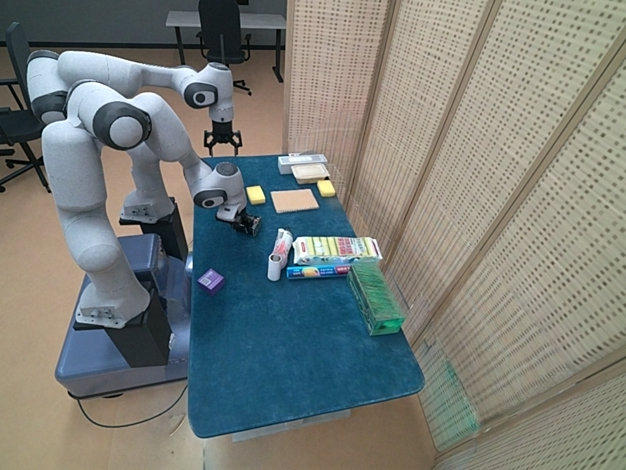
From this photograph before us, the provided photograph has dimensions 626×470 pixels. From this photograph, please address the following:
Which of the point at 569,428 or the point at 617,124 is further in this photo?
the point at 617,124

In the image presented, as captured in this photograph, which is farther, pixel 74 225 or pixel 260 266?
pixel 260 266

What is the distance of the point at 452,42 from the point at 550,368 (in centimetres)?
118.0

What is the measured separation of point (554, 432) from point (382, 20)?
1.60 meters

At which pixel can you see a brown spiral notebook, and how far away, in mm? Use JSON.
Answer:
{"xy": [287, 204], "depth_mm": 1527}

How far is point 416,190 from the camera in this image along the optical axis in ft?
5.34

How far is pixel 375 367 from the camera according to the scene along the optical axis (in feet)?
3.32

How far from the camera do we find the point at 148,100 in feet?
2.40

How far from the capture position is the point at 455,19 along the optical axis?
48.36 inches

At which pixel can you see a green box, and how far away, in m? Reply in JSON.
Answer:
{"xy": [377, 309], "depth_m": 1.053}

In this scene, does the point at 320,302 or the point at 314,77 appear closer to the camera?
the point at 320,302

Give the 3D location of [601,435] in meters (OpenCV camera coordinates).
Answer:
(0.455, 0.318, 0.530)

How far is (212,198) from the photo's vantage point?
1015 mm

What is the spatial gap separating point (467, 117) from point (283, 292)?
97.6 centimetres

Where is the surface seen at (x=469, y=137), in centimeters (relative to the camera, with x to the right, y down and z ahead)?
(59.9, -37.3, 126.0)

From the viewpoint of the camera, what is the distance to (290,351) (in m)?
1.02

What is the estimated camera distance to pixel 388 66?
158.9 cm

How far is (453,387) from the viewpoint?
4.509ft

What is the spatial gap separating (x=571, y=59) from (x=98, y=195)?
49.82 inches
